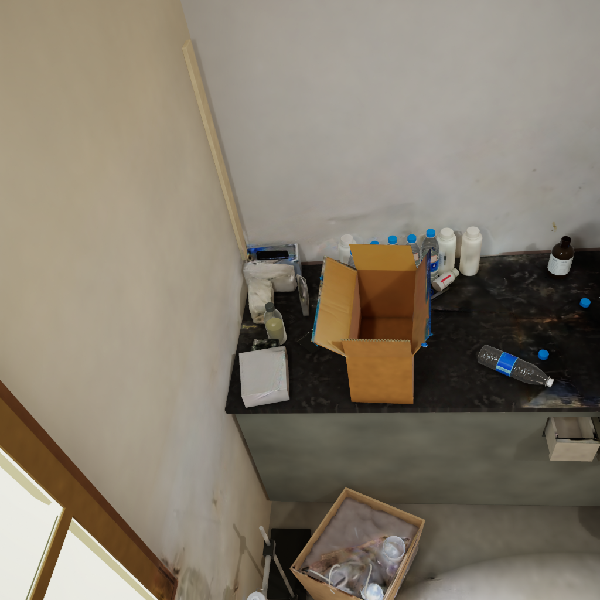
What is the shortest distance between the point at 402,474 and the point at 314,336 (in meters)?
0.800

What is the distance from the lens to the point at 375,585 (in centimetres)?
192.9

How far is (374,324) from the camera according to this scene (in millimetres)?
1944

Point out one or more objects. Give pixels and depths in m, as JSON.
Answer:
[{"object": "big brown cardboard box", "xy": [394, 297], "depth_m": 1.878}, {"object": "clear water bottle", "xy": [500, 357], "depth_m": 1.710}, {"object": "white box", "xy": [271, 373], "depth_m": 1.782}, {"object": "tall white bottle", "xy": [469, 252], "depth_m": 1.960}]

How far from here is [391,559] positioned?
1979mm

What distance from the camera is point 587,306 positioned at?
1871 millimetres

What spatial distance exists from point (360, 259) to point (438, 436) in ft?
2.082

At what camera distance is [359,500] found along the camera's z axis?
2.154 meters

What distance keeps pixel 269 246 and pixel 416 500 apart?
113.7 cm

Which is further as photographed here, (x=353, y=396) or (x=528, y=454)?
(x=528, y=454)

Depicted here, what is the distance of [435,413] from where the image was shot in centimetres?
175.7

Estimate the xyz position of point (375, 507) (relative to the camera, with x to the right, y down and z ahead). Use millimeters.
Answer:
(285, 778, 2128)

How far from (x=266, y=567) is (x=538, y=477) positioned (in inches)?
39.59

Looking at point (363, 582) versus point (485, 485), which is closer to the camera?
point (363, 582)

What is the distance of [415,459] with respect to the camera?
1.977 m

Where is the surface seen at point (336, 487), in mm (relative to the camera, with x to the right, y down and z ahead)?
(141, 725, 2185)

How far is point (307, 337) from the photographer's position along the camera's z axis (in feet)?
6.351

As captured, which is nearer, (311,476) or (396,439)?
(396,439)
